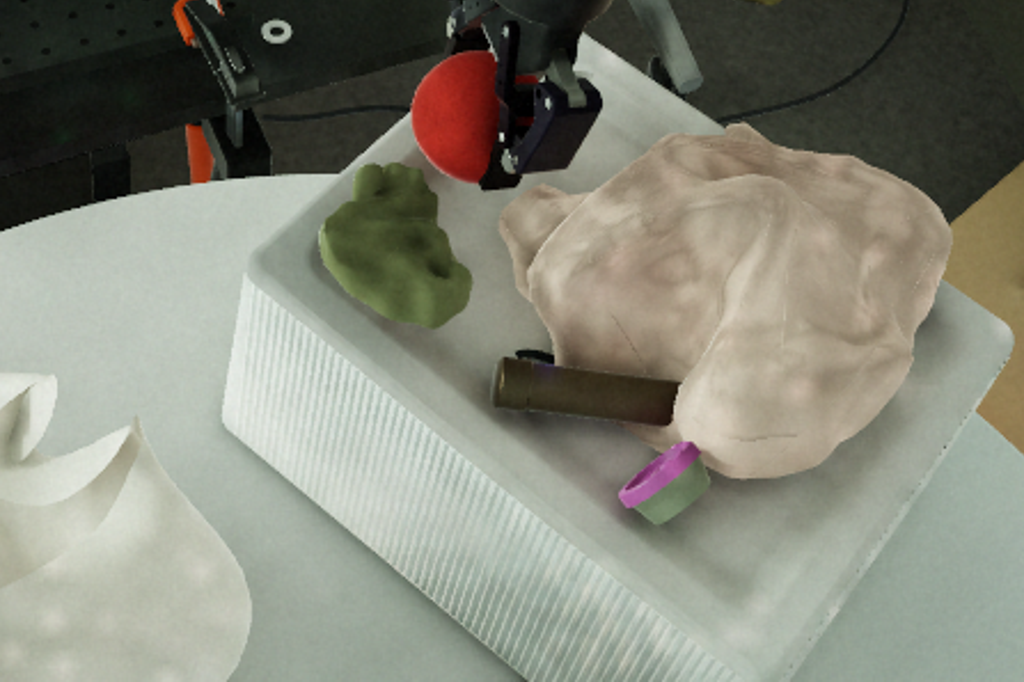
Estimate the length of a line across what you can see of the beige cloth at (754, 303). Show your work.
True size ≈ 22.6 cm
Opposite edges: (501, 215), (913, 359)
Size in pixels = √((913 - 501)² + (359 - 215)²) = 436 px
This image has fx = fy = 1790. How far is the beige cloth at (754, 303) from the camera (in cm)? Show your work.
Depth = focal length · true size / size in pixels = 1790 · 22.6 / 436 = 92.8 cm
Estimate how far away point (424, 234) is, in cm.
90.6
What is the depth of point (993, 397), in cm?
200.6
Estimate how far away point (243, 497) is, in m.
1.02
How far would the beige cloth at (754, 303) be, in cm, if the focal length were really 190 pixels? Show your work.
Depth = focal length · true size / size in pixels = 190 · 22.6 / 436 = 9.8 cm
